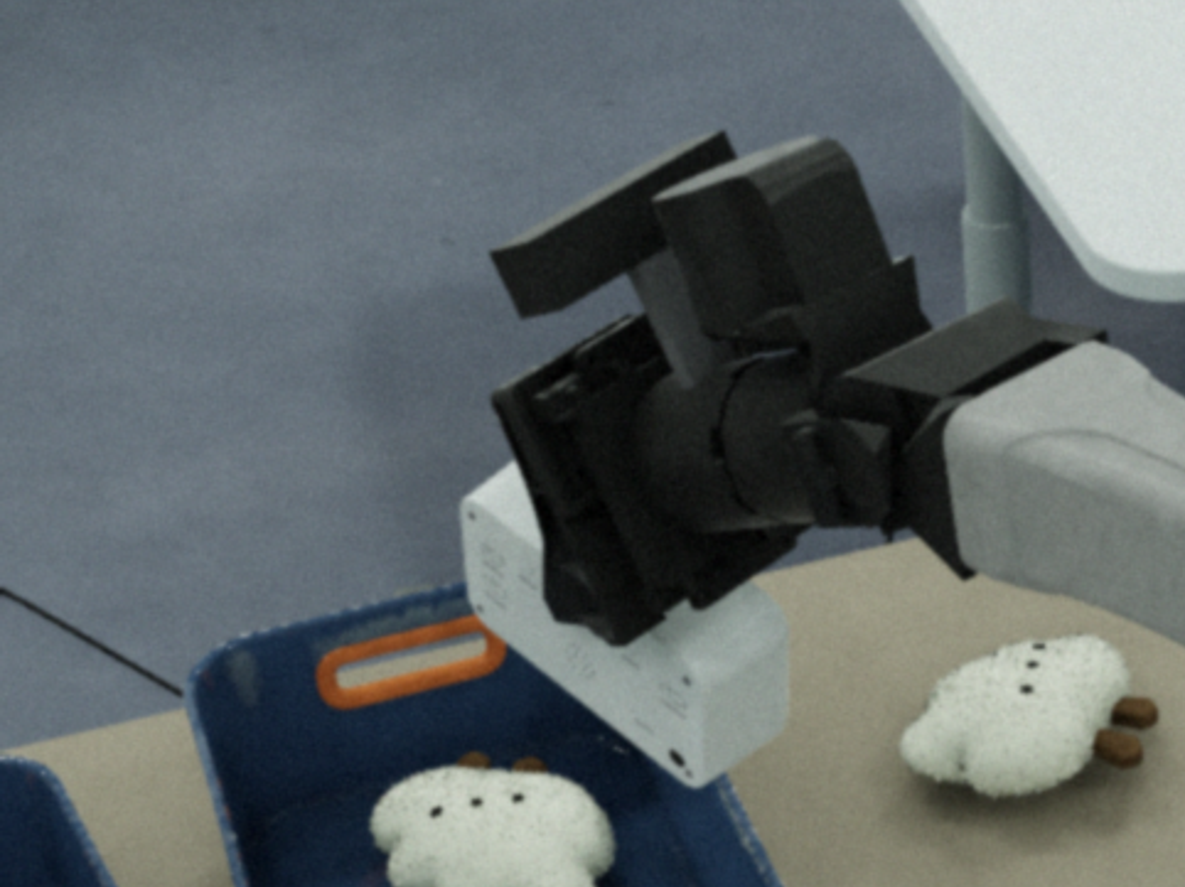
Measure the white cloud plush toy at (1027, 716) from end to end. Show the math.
Real size ≈ 10.5 cm
Edges: (899, 750), (1128, 690)
Apparent size = √((1128 - 899)² + (750 - 690)²) = 237 px
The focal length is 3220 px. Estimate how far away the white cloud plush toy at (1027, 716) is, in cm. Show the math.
Depth = focal length · real size / apparent size = 3220 · 10.5 / 237 = 142.7 cm
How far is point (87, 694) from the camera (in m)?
3.022
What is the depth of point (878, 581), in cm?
154.6
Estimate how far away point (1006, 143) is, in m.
2.223
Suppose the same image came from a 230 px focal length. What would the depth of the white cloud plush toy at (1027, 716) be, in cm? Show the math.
Depth = focal length · real size / apparent size = 230 · 10.5 / 237 = 10.2 cm
